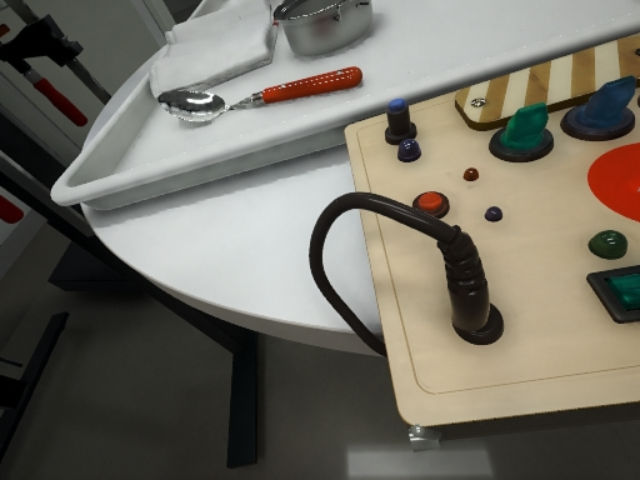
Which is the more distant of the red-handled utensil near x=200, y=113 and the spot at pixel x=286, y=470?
spot at pixel x=286, y=470
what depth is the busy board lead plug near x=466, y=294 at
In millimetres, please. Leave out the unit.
76
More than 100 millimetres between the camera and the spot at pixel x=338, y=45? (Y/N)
Y.
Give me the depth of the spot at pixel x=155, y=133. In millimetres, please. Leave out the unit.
324
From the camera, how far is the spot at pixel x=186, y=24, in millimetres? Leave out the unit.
419
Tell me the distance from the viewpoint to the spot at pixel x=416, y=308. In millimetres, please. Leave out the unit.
100
